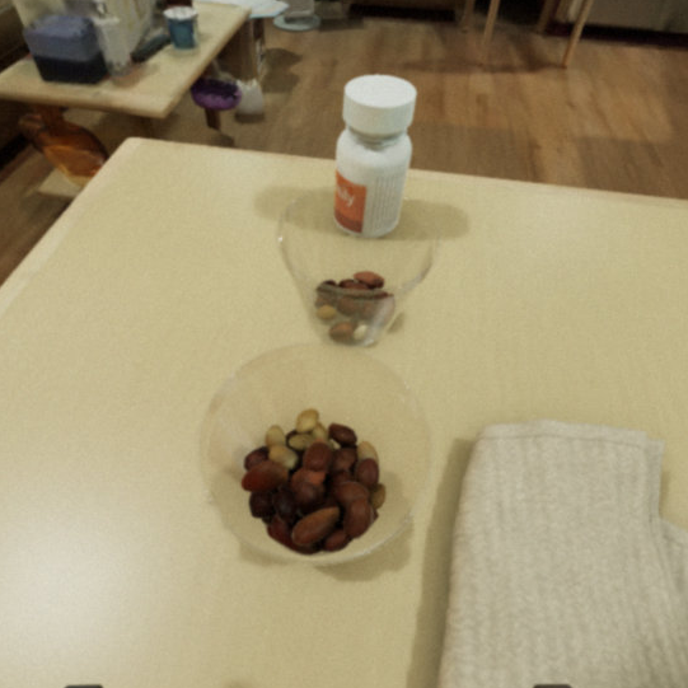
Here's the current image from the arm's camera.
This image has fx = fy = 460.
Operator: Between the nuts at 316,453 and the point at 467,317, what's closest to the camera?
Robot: nuts at 316,453
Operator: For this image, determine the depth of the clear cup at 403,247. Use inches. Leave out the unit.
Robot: 11.0
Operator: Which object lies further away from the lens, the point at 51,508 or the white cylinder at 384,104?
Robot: white cylinder at 384,104
